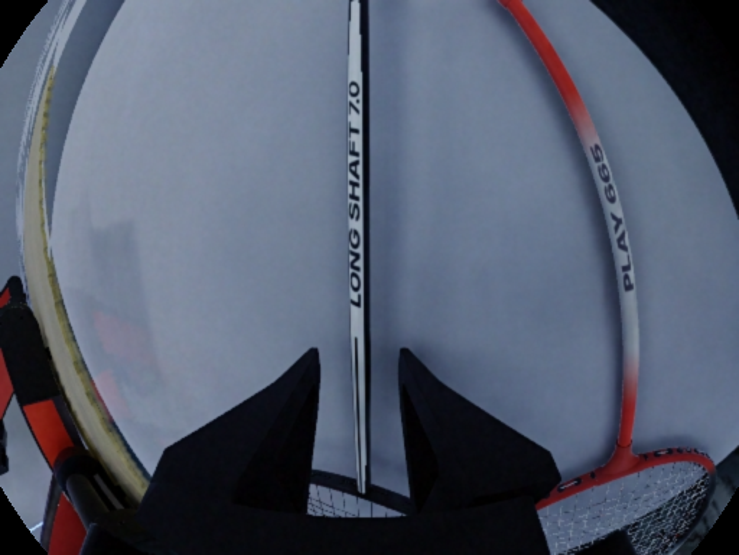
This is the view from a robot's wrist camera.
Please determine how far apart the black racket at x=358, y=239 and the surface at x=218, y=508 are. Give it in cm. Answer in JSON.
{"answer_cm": 7.8}
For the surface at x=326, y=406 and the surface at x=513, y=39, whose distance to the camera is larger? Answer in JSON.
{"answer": "surface at x=326, y=406"}
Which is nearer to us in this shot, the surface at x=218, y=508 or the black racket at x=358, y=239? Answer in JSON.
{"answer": "surface at x=218, y=508"}
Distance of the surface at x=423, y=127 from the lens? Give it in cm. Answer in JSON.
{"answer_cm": 10.2}
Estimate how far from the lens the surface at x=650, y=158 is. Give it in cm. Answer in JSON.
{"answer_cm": 7.0}
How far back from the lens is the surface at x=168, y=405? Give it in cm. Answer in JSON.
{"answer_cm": 22.6}
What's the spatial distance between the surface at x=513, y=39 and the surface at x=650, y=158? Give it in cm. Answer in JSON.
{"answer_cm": 7.3}
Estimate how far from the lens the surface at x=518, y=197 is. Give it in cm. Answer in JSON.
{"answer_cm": 9.5}
